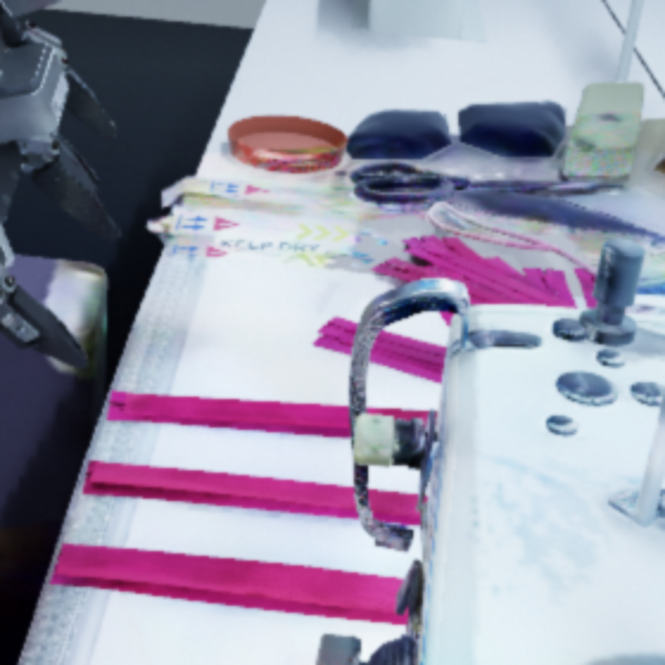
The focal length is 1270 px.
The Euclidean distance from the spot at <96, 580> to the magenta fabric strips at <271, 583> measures 3.5 inches.
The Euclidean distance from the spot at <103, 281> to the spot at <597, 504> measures 48.7 inches.
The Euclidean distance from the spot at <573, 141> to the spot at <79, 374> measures 23.2 inches.
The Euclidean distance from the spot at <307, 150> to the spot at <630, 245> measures 33.3 inches.
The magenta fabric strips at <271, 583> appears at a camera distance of 25.3 inches.
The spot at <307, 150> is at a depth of 48.4 inches.
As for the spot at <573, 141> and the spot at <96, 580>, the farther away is the spot at <573, 141>.
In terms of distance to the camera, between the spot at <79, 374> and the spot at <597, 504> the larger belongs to the spot at <79, 374>.
